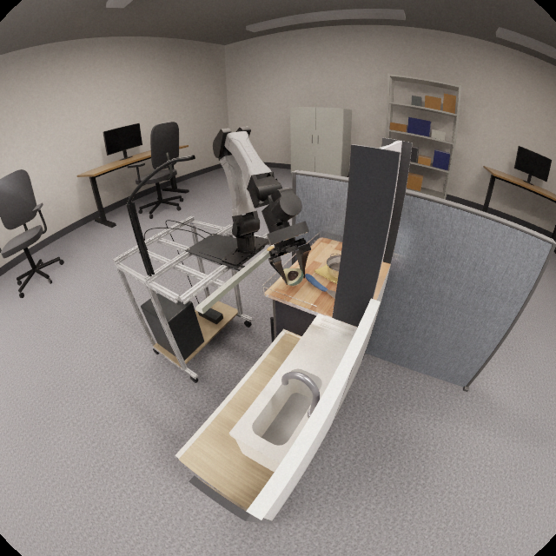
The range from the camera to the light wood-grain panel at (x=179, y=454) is 454 millimeters.
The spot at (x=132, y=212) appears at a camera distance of 670 millimeters.
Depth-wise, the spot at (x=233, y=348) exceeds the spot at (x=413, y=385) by 241 millimeters.
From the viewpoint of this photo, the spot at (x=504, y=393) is 913 millimeters away.
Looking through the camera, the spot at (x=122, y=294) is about 1691 millimeters away.
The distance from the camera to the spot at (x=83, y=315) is 1490 millimeters.
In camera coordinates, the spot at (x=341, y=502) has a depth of 676 millimeters.
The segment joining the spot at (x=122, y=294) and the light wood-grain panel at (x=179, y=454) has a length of 1571 millimeters.
